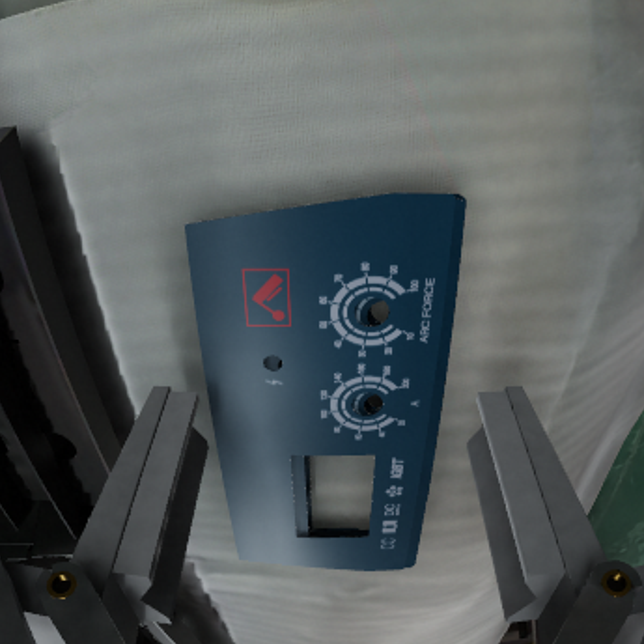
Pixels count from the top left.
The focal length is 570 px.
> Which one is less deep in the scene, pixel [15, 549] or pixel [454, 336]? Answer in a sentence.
Pixel [454, 336] is in front.
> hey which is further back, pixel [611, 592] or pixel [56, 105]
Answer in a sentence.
The farther one is pixel [56, 105].
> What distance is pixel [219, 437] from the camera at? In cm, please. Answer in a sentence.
It's roughly 16.5 centimeters from the lens.
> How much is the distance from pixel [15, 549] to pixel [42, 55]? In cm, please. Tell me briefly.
Around 17.3 centimeters.
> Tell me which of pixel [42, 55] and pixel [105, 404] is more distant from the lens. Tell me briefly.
pixel [105, 404]
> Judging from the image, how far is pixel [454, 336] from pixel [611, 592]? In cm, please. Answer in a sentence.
I get 8.5 centimeters.
